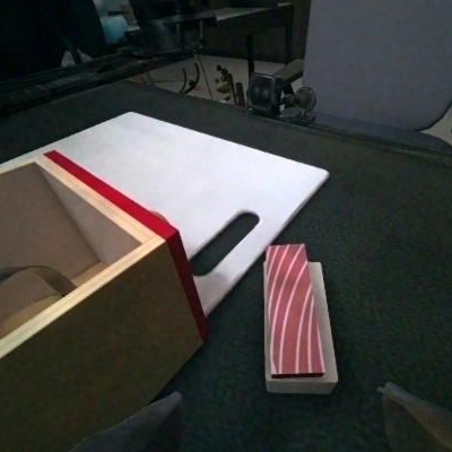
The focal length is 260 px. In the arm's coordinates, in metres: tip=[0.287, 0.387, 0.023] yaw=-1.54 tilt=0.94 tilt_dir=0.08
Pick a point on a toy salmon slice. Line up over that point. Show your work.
Toy salmon slice: pixel (287, 319)
Going straight down, the gripper lands at: (279, 434)
Offset right in the picture ≈ 0.006 m
Offset up in the picture ≈ 0.042 m
Picture right, in the arm's axes = (cos(yaw), sin(yaw)) = (cos(-1.54), sin(-1.54)) = (0.031, -1.000)
Picture up, in the arm's axes = (-sin(yaw), cos(yaw)) = (1.000, 0.031)
Move = offset right * picture right + offset up * picture up = 0.006 * (0.031, -1.000) + 0.042 * (1.000, 0.031) = (0.042, -0.005) m
Goal = tip + move = (0.287, 0.387) + (0.042, -0.005) = (0.329, 0.382) m
Distance to move = sqrt(0.042^2 + (-0.005)^2) = 0.042 m
Lined up already (within 0.02 m)? 0.042 >= 0.02, so no
